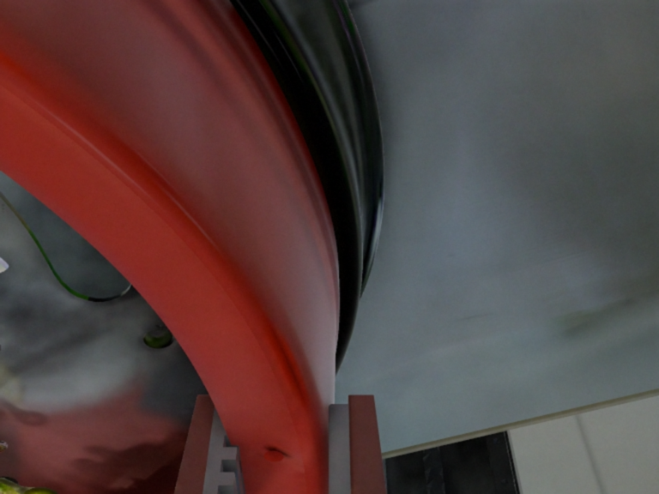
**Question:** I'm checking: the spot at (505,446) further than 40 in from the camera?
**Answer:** no

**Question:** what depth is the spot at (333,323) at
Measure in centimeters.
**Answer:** Close to 13.1 cm.

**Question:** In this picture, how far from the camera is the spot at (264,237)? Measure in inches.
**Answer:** Estimated at 3.8 in.

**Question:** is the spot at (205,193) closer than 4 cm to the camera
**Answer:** no

